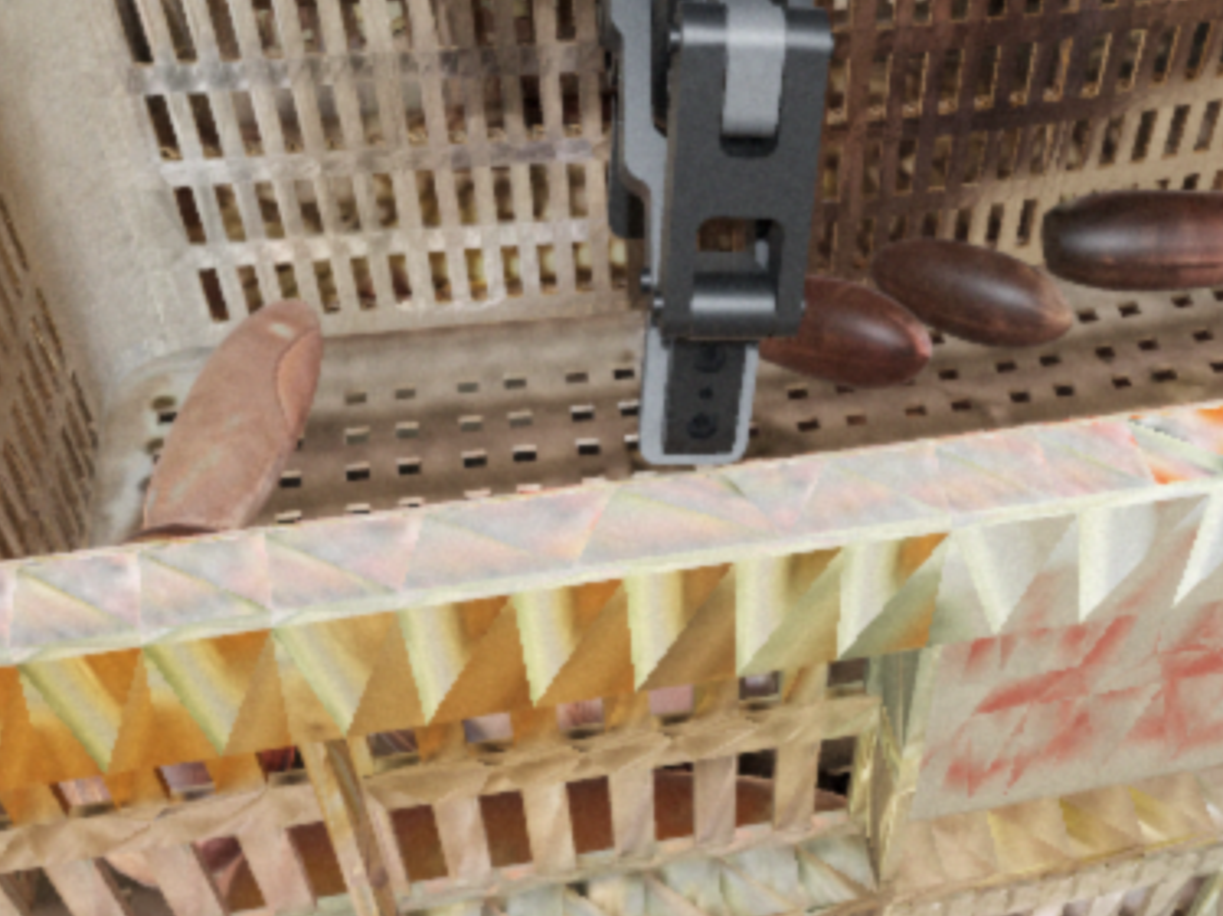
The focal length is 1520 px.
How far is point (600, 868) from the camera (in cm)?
26.5
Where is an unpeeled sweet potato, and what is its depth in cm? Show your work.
Location: (1178, 256)
Edge pixels: (1170, 189), (1170, 291)
Size in pixels = 291 - 189 = 102 px
True size ≈ 4.1 cm
Depth = focal length × true size / size in pixels = 1520 × 4.1 / 102 = 61.1 cm
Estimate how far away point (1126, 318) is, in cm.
63.3
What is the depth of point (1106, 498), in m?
0.199
